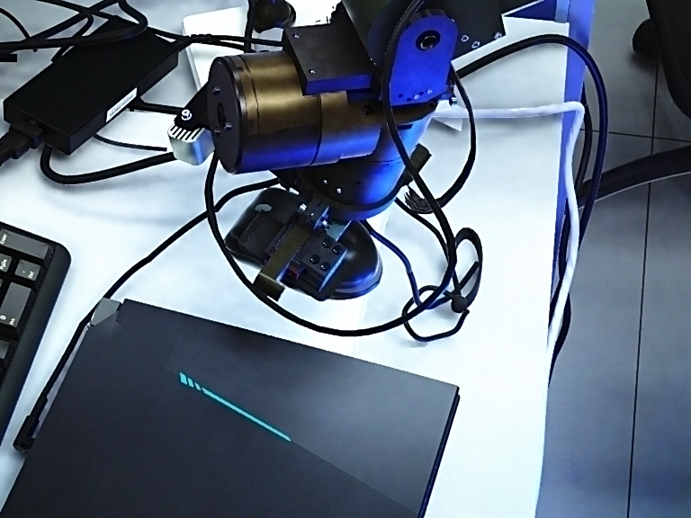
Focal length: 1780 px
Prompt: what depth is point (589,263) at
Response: 7.3 feet.

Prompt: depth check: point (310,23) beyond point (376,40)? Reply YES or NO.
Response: YES.

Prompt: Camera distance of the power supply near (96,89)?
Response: 4.1 feet.

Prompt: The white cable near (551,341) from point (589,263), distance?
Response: 2.8 feet.

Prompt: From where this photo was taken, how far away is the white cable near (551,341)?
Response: 4.5 feet.

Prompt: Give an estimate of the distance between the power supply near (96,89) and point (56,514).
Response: 1.1 feet.

